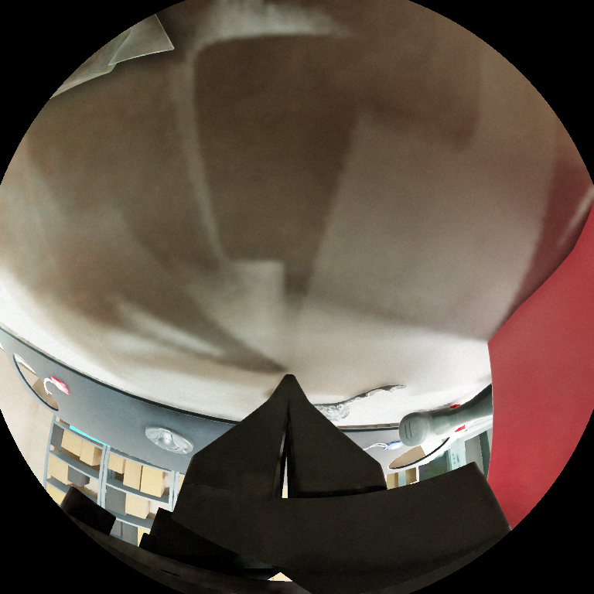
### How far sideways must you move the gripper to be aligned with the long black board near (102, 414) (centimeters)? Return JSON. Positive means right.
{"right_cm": -34.7}

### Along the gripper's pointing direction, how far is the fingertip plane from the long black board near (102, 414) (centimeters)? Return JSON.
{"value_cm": 7.0}

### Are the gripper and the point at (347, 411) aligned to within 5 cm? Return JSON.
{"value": false}

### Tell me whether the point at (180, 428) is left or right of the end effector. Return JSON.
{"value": "left"}

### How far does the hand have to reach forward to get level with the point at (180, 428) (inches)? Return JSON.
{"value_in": 3.3}

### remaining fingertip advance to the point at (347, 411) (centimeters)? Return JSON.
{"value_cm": 3.7}

